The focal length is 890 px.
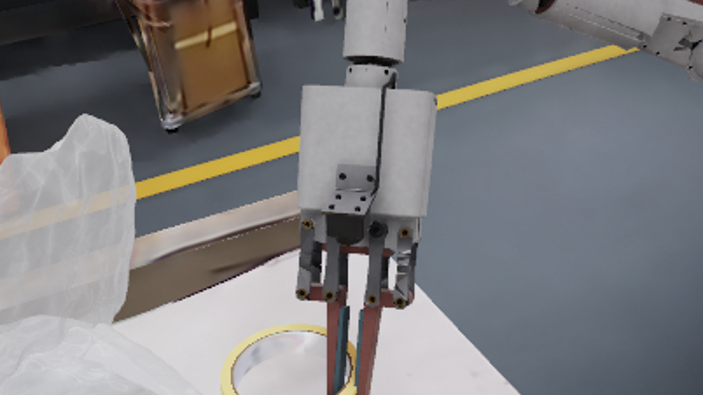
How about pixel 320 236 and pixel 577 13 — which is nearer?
pixel 320 236

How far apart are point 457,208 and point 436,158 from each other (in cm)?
24.9

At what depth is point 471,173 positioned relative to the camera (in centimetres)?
240.3

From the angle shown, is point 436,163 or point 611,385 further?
point 436,163

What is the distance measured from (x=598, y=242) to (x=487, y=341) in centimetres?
46.6

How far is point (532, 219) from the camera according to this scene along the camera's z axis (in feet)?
7.30

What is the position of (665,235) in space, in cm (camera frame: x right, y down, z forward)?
(77.8, 9.3, 216.2)

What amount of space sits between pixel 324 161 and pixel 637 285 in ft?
5.24

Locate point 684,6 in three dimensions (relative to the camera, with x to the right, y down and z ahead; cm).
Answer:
(27.3, -15.7, 71.9)

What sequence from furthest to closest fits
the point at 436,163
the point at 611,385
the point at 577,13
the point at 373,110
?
the point at 436,163 > the point at 611,385 > the point at 577,13 > the point at 373,110

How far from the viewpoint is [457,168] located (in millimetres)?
2425

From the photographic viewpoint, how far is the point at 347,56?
1.914 ft

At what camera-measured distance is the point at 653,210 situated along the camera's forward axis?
224.8cm

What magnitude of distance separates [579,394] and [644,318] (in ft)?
0.94

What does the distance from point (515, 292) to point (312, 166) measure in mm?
1491

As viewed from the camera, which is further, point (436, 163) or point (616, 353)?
point (436, 163)

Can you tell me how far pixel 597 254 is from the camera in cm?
210.4

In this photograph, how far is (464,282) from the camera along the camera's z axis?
6.653 ft

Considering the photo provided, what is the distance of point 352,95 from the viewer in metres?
0.57

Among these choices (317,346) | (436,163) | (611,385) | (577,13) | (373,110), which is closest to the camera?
(373,110)

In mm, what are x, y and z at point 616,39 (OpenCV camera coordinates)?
(213, -127, 705)

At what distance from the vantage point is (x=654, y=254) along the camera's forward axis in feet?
6.89

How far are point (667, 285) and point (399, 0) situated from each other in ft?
5.32
